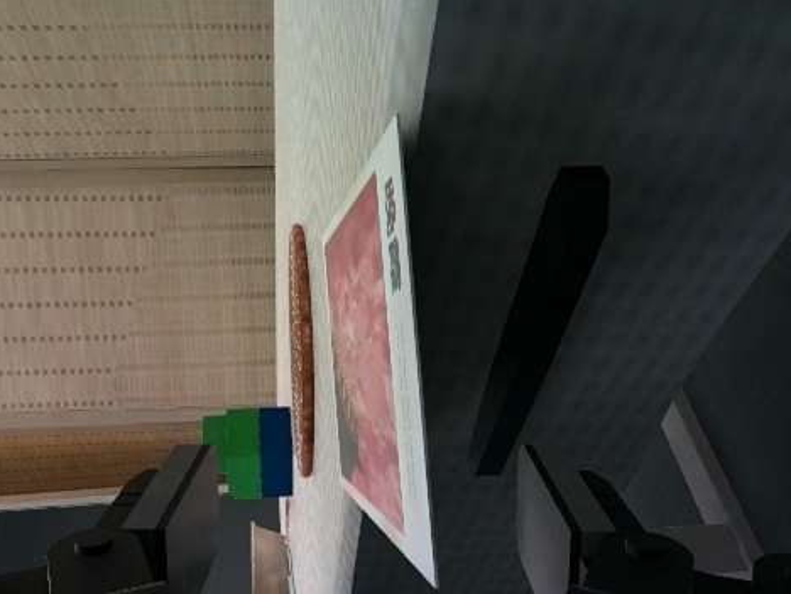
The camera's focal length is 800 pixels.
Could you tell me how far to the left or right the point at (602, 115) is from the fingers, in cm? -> right by 5.0 centimetres
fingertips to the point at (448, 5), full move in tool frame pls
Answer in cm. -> right by 1.5 centimetres, up by 9.0 centimetres, forward by 1.6 centimetres
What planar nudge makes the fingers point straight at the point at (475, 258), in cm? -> right by 2.7 centimetres, up by 3.7 centimetres
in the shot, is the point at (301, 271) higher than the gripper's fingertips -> yes
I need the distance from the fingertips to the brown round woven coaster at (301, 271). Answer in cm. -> 30.2 centimetres
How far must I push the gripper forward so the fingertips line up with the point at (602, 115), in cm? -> 3.7 centimetres
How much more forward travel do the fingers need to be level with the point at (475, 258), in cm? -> 5.8 centimetres
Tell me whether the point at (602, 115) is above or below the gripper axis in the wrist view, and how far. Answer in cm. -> up by 7.1 centimetres
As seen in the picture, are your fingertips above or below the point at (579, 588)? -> above
